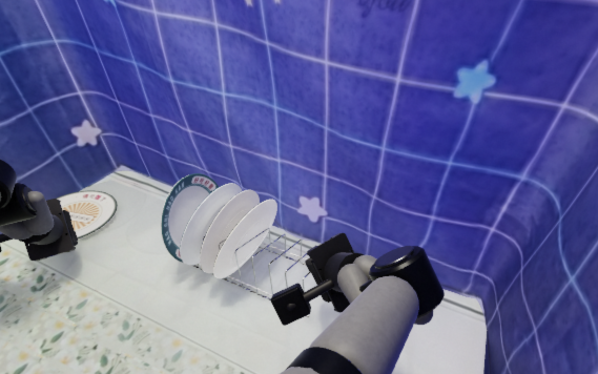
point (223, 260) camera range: 58.5 cm
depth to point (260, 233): 65.8 cm
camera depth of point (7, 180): 51.3 cm
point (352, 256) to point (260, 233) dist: 27.0 cm
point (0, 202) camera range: 50.8 cm
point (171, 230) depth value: 64.7 cm
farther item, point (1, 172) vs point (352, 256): point (1, 172)
